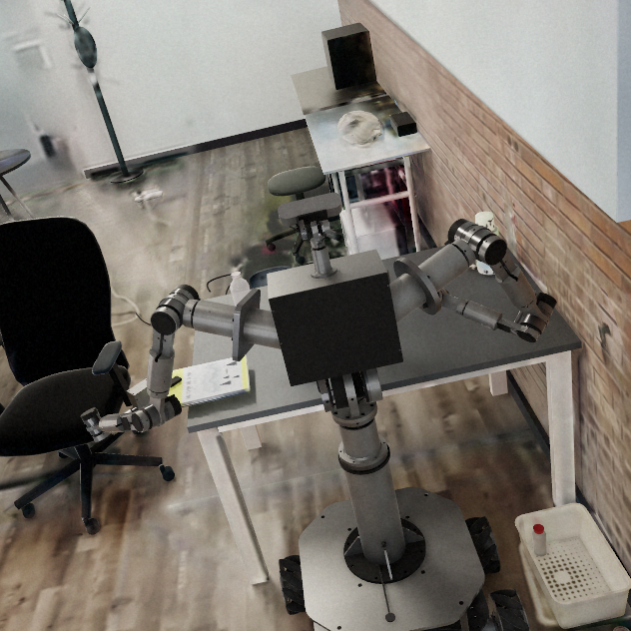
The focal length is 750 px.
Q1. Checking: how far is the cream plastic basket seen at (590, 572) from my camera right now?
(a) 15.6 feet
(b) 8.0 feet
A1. (b)

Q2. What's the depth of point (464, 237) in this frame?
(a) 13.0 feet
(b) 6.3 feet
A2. (b)

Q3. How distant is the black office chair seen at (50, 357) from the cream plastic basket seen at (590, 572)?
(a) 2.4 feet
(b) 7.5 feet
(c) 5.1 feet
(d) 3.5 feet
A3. (b)

